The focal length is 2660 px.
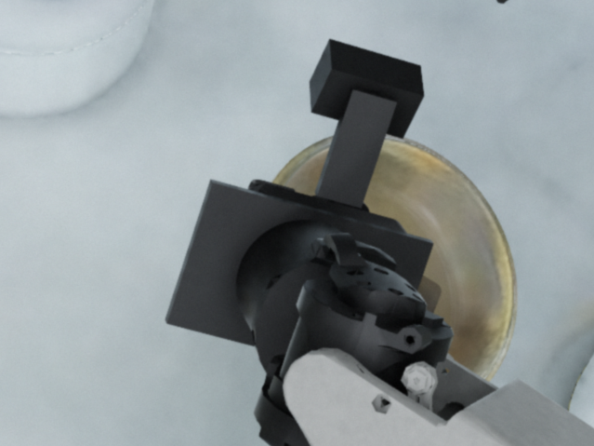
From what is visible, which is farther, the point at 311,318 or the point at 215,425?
the point at 215,425

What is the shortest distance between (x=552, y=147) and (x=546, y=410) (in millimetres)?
410

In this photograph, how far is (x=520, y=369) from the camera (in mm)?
1361

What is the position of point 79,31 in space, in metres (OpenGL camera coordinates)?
(-0.108, 0.095, -1.325)

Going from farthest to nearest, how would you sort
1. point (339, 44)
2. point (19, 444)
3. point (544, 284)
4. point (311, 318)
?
point (544, 284), point (19, 444), point (339, 44), point (311, 318)

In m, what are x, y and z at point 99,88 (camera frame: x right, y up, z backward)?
(-0.103, 0.070, -1.386)

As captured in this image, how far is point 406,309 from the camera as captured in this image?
1016 millimetres

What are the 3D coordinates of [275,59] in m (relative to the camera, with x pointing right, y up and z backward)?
(-0.011, 0.087, -1.424)

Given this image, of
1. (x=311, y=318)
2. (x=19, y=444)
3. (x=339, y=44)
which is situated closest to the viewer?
(x=311, y=318)

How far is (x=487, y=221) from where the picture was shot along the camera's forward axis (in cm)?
129.6

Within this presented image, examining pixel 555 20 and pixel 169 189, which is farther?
pixel 555 20

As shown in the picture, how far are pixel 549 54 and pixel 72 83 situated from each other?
270 mm

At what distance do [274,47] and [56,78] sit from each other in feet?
0.443

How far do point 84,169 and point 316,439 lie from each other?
41.0 cm

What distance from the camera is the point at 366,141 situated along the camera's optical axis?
112.2 centimetres

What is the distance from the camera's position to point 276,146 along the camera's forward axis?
1399 mm

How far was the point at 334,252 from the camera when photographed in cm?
107.0

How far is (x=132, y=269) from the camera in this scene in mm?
1351

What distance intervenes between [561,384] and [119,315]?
0.228 metres

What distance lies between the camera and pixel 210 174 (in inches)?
54.49

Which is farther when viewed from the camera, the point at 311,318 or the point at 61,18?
the point at 61,18

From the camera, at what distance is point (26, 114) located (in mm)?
1378

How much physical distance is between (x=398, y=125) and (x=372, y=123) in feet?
0.055
